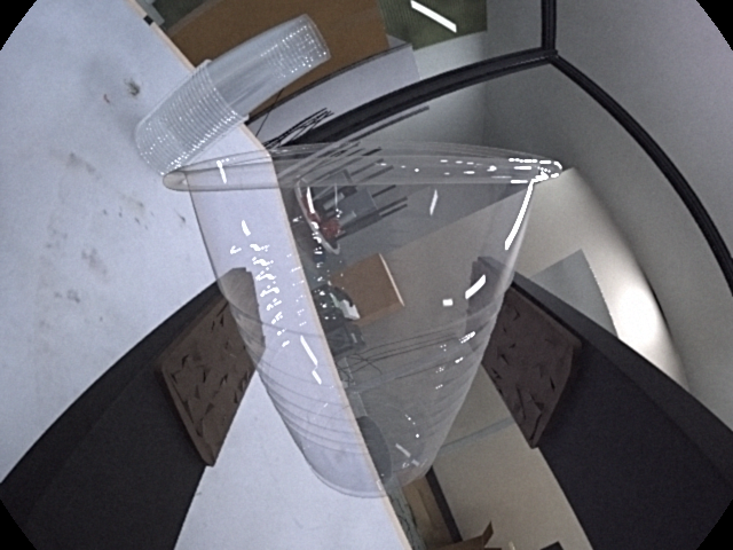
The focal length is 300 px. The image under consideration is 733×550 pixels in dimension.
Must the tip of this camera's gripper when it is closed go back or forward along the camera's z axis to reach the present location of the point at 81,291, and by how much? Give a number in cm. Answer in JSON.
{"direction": "forward", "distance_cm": 2.6}

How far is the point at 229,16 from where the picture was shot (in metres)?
1.013

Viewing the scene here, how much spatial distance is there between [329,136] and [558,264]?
1.462m

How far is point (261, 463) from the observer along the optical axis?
0.602 ft

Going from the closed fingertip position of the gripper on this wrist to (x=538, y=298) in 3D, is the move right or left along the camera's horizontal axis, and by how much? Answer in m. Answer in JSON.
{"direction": "right", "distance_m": 0.034}

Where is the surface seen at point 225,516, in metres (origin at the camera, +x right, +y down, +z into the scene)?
(-0.086, 0.147, 0.123)

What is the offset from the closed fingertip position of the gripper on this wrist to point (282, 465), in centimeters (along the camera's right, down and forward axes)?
(-6.9, 14.9, 12.2)

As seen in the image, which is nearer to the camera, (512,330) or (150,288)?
(512,330)

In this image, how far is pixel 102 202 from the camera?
0.138 m

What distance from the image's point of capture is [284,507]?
0.571 ft

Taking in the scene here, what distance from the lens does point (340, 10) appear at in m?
1.213

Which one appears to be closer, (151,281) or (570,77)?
(151,281)

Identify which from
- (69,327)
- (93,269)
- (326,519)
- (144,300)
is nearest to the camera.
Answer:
(69,327)

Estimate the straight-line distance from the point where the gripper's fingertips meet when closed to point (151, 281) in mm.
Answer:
170

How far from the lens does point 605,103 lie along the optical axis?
0.875 metres

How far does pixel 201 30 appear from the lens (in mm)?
1008

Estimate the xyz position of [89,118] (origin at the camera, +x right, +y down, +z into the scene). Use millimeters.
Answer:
(-211, -119, 132)

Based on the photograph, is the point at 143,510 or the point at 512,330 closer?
the point at 143,510

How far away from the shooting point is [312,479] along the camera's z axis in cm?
22.7

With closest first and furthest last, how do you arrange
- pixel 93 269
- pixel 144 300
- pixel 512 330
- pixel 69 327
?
1. pixel 512 330
2. pixel 69 327
3. pixel 93 269
4. pixel 144 300

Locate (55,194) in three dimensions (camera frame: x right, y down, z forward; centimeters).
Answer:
(-18.2, -4.7, 9.9)

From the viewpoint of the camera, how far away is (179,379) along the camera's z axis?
3.8cm

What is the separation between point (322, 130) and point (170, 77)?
1029mm

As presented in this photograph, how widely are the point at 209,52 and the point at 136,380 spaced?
1.877 meters

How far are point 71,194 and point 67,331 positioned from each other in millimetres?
87

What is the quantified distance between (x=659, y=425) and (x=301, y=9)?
188.9 centimetres

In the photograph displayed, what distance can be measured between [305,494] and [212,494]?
10.6cm
